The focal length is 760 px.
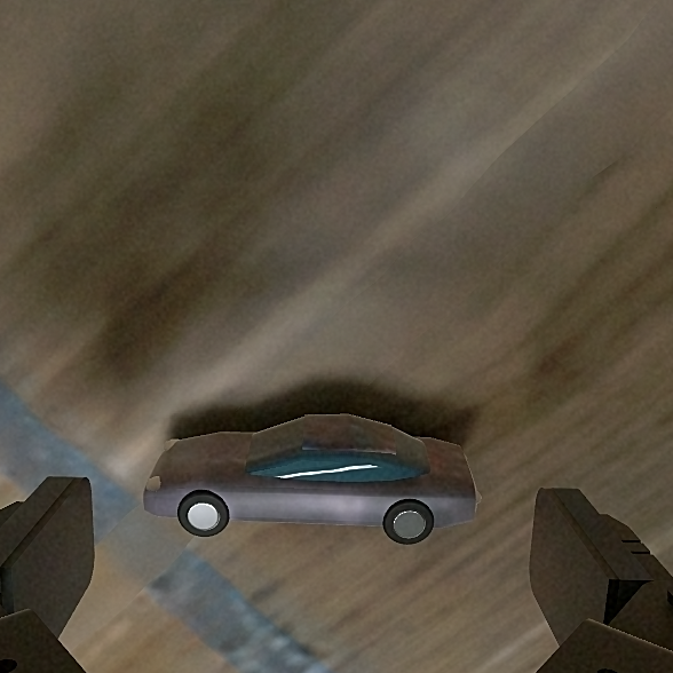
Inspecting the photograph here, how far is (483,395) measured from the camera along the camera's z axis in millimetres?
180

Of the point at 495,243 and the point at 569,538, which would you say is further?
the point at 495,243

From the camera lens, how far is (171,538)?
0.192m

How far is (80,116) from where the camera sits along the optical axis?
15.9cm

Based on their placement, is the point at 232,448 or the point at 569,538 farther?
the point at 232,448

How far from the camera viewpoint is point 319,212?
166 mm

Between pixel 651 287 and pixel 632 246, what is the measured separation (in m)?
0.011

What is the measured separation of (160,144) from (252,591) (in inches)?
4.52

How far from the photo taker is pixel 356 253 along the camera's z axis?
16.9 cm

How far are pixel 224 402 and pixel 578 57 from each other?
108 millimetres

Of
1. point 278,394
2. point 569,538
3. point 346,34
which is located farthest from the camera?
point 278,394

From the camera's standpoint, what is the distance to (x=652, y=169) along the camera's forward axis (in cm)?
16.4

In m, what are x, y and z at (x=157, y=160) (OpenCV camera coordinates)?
(-0.038, -0.037, 0.162)

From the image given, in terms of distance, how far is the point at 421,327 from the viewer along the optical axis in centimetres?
17.4

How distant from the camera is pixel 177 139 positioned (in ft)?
0.527

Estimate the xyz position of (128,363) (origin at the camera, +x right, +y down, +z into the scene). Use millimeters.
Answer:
(-49, 6, 177)

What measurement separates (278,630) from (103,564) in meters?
0.050
